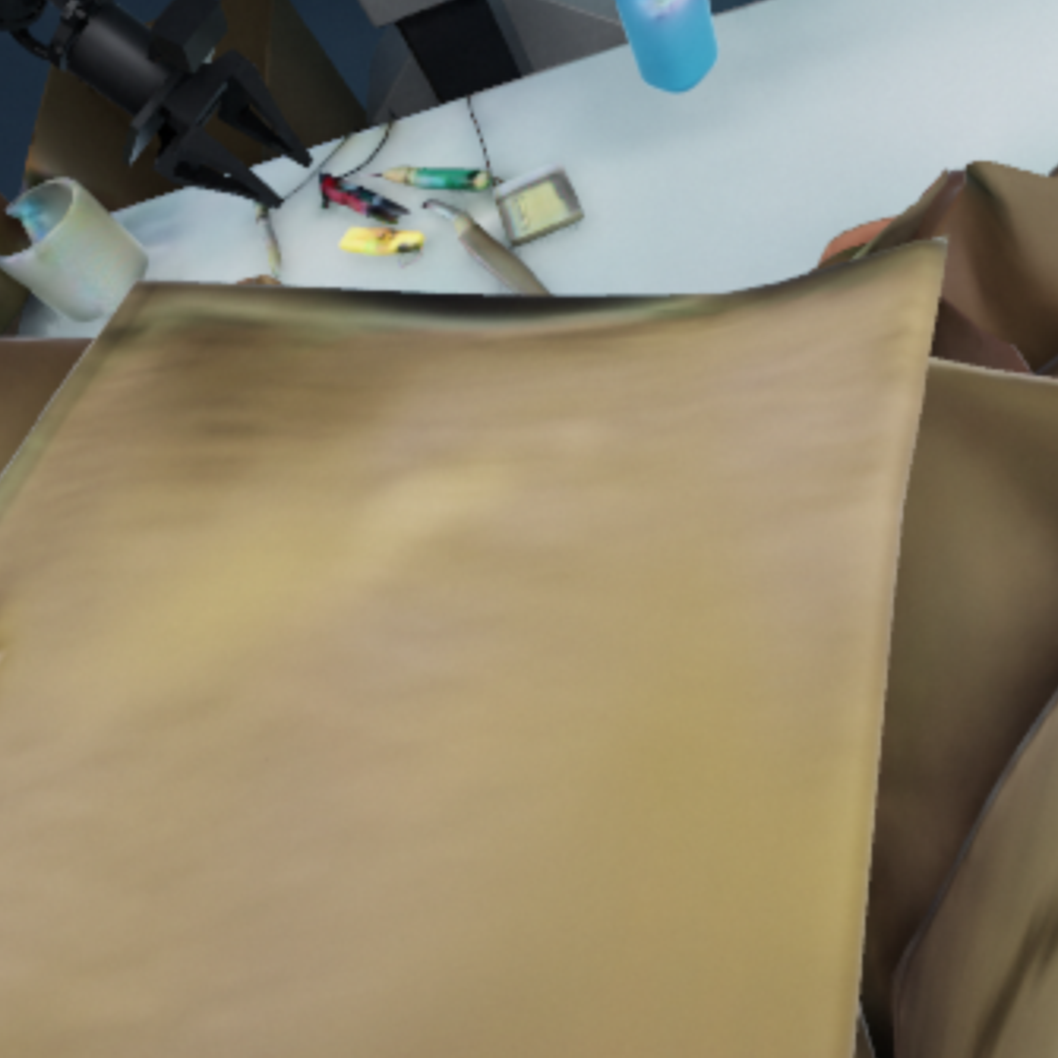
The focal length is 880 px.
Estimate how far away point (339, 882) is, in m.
0.18
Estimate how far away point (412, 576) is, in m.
0.21
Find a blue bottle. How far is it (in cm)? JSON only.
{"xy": [690, 48], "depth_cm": 56.0}
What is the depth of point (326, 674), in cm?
20.0
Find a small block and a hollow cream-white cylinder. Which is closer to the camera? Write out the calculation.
Small block: pixel (544, 200), depth ≈ 64.9 cm
Hollow cream-white cylinder: pixel (80, 247), depth ≈ 72.1 cm
Compare the depths: 64.9 < 72.1
Closer: small block
